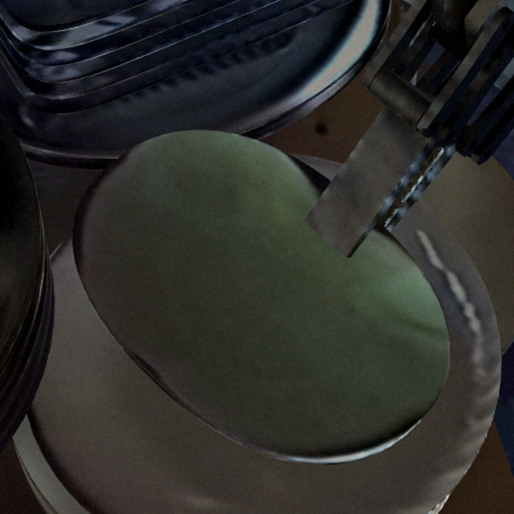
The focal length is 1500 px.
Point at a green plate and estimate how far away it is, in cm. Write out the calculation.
Position in the image: (226, 275)
Edge pixels: (106, 167), (414, 426)
Apparent size = √((414 - 106)² + (426 - 167)²) = 402 px
Real size ≈ 16.1 cm
Depth = focal length × real size / apparent size = 1500 × 16.1 / 402 = 60.1 cm
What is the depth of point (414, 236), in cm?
64.9
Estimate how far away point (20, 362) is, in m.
0.555
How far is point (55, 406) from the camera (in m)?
0.605
